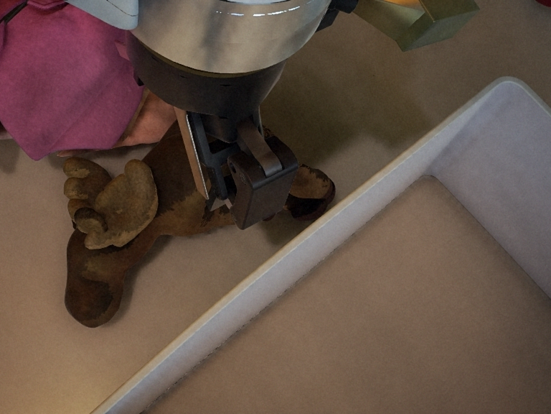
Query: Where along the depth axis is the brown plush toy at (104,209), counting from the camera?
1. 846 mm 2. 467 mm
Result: 2
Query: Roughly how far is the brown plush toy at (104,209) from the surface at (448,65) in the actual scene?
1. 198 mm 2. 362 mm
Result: 2
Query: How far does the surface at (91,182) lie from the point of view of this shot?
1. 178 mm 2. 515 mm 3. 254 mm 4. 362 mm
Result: 2
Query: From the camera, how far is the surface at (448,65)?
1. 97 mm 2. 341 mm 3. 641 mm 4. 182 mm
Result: 3
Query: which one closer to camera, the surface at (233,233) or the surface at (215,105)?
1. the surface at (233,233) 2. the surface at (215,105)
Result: 2
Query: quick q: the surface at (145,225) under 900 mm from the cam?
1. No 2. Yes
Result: 2
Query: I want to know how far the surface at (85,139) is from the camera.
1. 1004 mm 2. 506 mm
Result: 2
